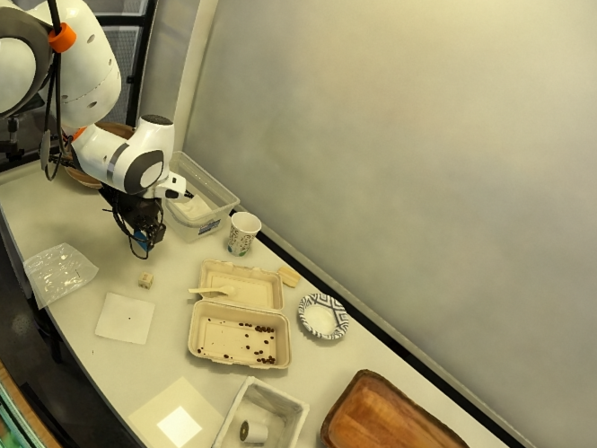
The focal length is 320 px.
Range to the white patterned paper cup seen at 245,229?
95.3 cm
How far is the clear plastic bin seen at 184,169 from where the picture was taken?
106.1 cm
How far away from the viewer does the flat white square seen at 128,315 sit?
64.8 cm
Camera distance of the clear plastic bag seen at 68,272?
62.6 cm
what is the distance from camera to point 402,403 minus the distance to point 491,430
-21.2 cm
